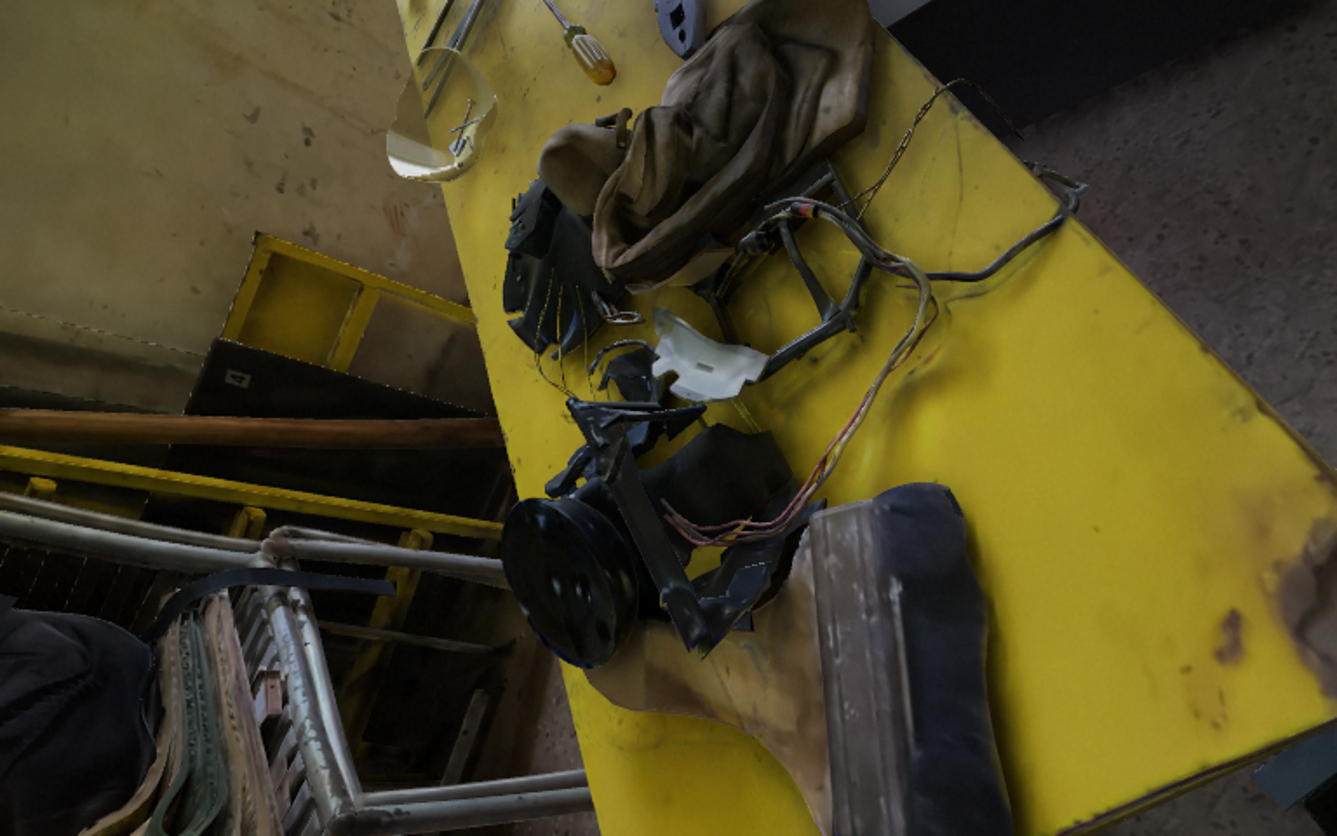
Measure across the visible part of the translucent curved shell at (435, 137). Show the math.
Actual span ≈ 10.5 cm
Endpoints: (418, 180), (468, 61)
Apparent span = √((468 − 418)² + (180 − 61)²) = 129 px
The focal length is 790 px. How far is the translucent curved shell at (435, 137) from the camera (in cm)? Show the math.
Depth = focal length × actual span ÷ apparent span = 790 × 10.5 ÷ 129 = 64.3 cm
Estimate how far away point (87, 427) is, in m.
0.98
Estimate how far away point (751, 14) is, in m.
0.43
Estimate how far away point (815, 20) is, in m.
0.39
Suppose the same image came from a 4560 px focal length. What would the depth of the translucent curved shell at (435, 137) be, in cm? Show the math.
Depth = focal length × actual span ÷ apparent span = 4560 × 10.5 ÷ 129 = 371.2 cm
